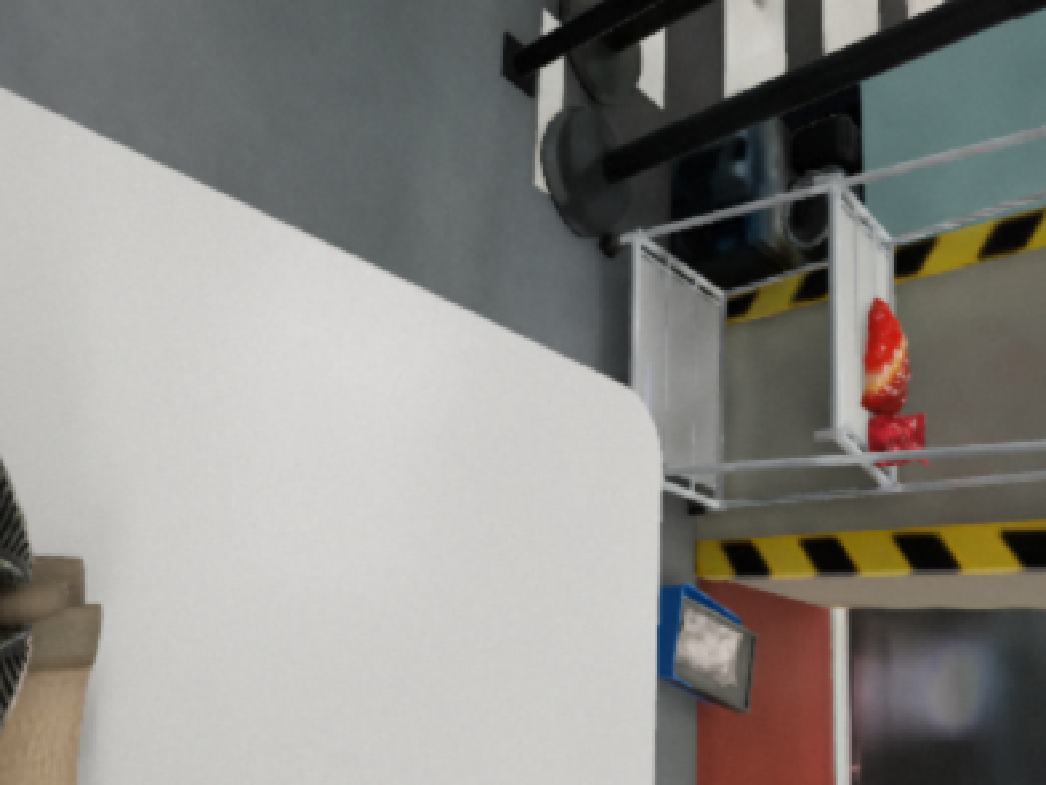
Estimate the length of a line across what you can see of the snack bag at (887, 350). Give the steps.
Actual size ~ 20.8 cm
Edge pixels: (883, 415), (890, 308)
Size in pixels = sqrt((890 - 883)**2 + (415 - 308)**2) = 107 px
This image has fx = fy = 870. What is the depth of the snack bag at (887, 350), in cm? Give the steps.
Depth = focal length * actual size / size in pixels = 870 * 20.8 / 107 = 169.1 cm
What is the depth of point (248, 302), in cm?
30.8
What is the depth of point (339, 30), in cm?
145.3
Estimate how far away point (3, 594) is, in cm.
18.7
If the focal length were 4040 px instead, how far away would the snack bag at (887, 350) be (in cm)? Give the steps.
Depth = focal length * actual size / size in pixels = 4040 * 20.8 / 107 = 785.3 cm
